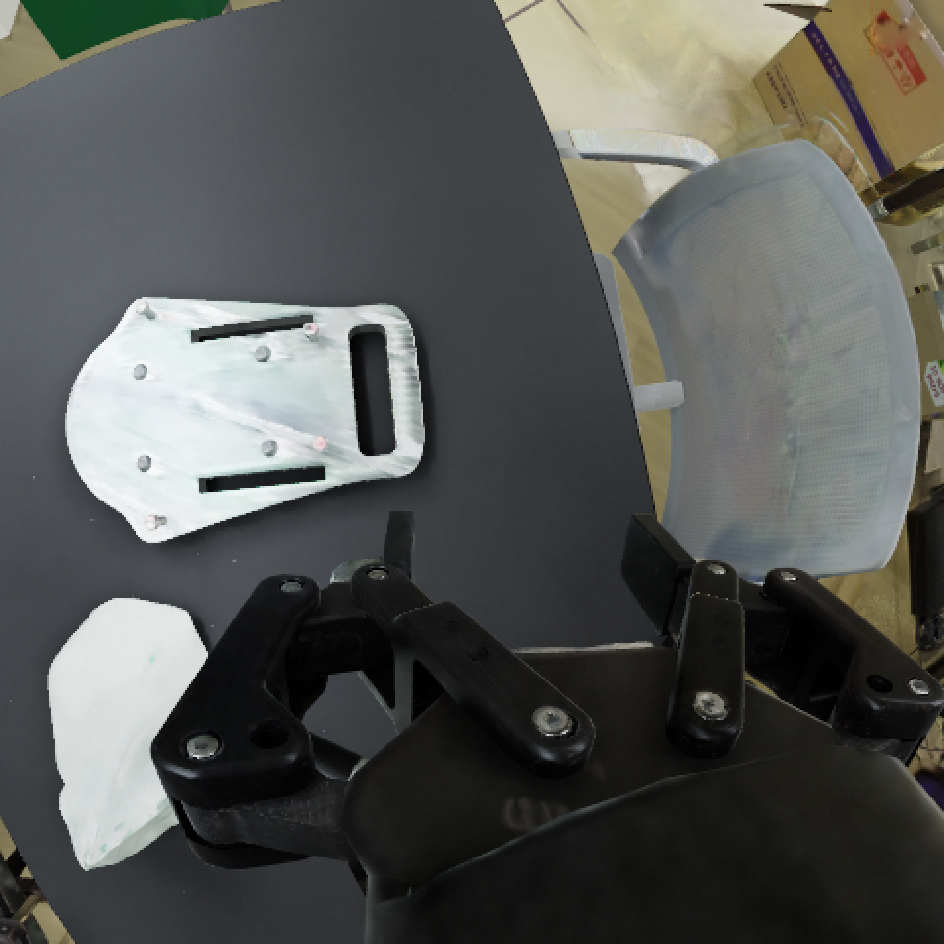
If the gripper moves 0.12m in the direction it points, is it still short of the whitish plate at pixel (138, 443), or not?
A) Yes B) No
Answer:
A
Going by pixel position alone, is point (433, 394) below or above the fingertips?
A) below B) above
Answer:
B
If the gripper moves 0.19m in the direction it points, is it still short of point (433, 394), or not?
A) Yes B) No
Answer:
A
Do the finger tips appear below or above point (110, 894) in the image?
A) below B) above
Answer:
B
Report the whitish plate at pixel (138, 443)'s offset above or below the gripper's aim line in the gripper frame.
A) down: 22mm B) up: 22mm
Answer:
A
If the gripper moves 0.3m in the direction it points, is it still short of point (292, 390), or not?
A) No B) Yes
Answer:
A
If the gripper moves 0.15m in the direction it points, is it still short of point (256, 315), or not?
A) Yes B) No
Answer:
A
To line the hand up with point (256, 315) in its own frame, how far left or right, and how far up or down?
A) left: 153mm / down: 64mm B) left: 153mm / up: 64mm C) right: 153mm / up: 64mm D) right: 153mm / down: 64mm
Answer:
B
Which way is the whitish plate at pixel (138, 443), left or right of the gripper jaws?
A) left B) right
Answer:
A
